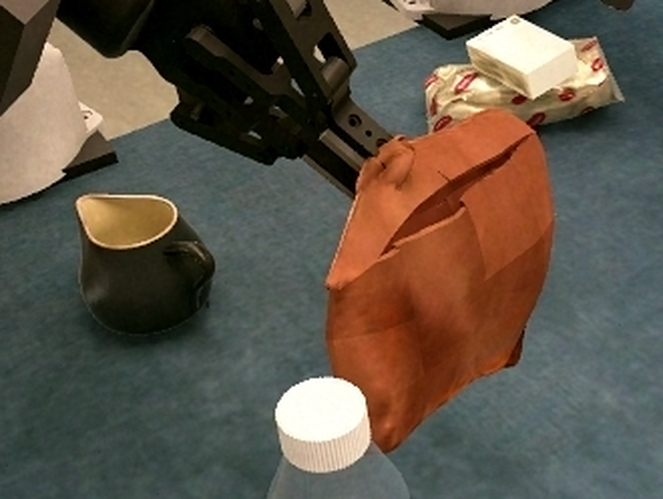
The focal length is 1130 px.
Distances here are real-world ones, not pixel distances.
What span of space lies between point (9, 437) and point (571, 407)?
345mm

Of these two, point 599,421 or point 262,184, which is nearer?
point 599,421

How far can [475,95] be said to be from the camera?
909 millimetres

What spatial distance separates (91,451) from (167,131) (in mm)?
381

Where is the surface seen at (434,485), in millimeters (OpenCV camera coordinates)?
(58, 132, 627)

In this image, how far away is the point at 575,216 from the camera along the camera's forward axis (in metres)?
0.816

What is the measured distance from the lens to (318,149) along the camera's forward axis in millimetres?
509

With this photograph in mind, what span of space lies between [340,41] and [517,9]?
2.103ft

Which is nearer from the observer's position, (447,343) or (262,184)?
(447,343)

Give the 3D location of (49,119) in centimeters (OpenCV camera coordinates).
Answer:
(-23.0, -10.6, 92.6)

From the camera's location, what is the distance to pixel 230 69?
479mm

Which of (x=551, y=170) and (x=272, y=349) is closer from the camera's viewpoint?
(x=272, y=349)

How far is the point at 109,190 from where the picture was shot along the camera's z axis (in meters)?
0.924

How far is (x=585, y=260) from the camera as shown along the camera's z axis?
2.538ft

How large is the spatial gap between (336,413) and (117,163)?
62.1 centimetres

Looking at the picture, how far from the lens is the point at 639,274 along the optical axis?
75.4 centimetres

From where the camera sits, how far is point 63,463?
0.677 m
